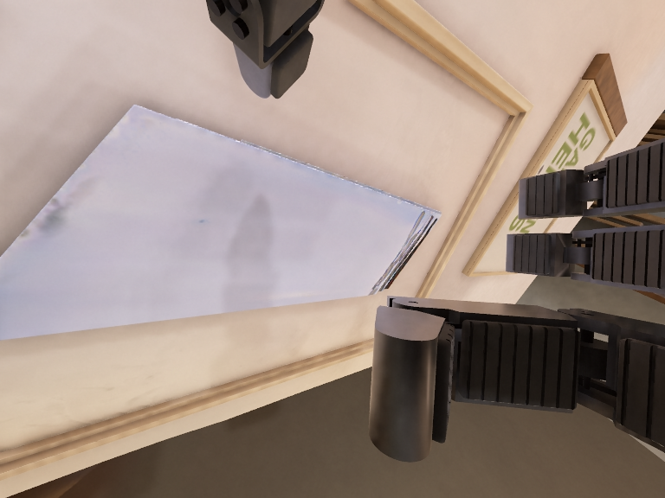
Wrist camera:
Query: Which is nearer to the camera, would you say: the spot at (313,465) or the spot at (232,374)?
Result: the spot at (232,374)
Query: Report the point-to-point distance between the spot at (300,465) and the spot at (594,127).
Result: 1121 millimetres
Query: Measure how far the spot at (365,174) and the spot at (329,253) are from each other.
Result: 87 millimetres
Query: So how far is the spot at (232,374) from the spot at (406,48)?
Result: 377 millimetres
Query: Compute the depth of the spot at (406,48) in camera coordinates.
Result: 200 millimetres
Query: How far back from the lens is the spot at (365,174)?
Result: 243 millimetres
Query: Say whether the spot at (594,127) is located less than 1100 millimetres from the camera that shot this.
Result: yes
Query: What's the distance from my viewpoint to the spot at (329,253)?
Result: 240 millimetres
